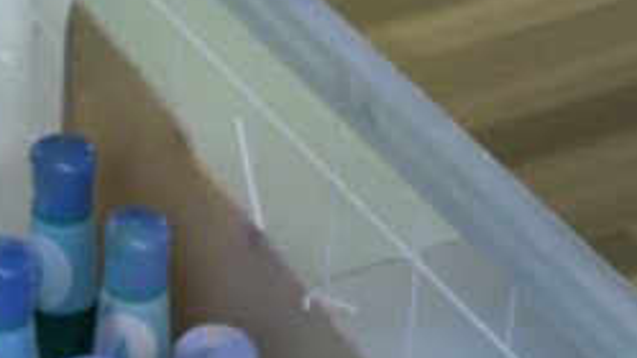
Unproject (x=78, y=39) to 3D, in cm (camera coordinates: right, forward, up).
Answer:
(-10.3, 158.0, 6.0)

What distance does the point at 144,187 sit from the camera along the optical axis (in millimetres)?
1558

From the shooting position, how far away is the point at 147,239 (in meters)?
1.489

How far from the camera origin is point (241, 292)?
1.502m

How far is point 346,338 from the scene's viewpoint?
1432mm

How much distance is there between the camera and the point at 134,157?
5.117 ft

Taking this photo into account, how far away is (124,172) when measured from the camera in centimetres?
157.3

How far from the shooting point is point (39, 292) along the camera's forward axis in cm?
156.1

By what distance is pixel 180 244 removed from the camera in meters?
1.541

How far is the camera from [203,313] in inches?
60.57

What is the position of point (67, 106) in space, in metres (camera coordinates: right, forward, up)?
(-0.110, 1.607, 0.032)
